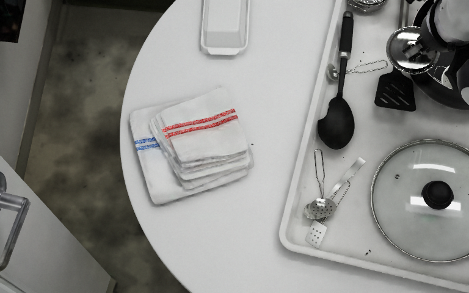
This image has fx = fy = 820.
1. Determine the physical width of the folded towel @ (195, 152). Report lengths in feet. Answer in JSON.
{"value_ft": 0.5}
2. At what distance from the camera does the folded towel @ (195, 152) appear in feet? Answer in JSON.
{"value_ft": 5.1}
